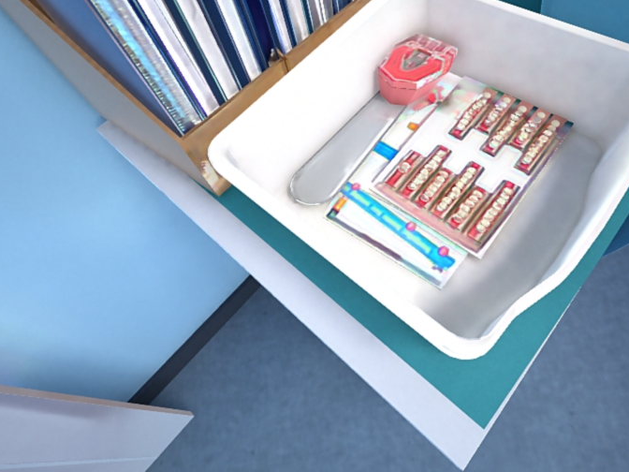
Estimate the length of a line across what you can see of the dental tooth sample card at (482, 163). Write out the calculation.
True span ≈ 13.7 cm
Edges: (424, 123), (525, 193)
Apparent span = √((525 − 424)² + (193 − 123)²) = 123 px
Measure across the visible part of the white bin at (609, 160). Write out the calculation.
True span ≈ 31.2 cm
Edges: (336, 31), (595, 238)
Apparent span = √((595 − 336)² + (238 − 31)²) = 332 px
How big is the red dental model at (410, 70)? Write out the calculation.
True span ≈ 9.2 cm
Edges: (384, 98), (438, 40)
Apparent span = √((438 − 384)² + (98 − 40)²) = 79 px
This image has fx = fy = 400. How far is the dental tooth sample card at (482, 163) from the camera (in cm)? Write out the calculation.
Distance = focal length × true span ÷ apparent span = 400 × 13.7 ÷ 123 = 44.6 cm
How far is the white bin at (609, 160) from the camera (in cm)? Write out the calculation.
Distance = focal length × true span ÷ apparent span = 400 × 31.2 ÷ 332 = 37.6 cm
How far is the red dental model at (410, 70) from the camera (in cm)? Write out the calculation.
Distance = focal length × true span ÷ apparent span = 400 × 9.2 ÷ 79 = 46.6 cm
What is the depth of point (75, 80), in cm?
48.4
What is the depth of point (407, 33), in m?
0.50
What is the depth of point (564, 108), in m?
0.44
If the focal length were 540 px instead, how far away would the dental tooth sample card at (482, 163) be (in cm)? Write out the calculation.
Distance = focal length × true span ÷ apparent span = 540 × 13.7 ÷ 123 = 60.1 cm
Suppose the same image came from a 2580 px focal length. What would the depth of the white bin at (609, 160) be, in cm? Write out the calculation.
Distance = focal length × true span ÷ apparent span = 2580 × 31.2 ÷ 332 = 242.5 cm
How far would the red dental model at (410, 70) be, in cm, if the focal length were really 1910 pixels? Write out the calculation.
Distance = focal length × true span ÷ apparent span = 1910 × 9.2 ÷ 79 = 222.4 cm
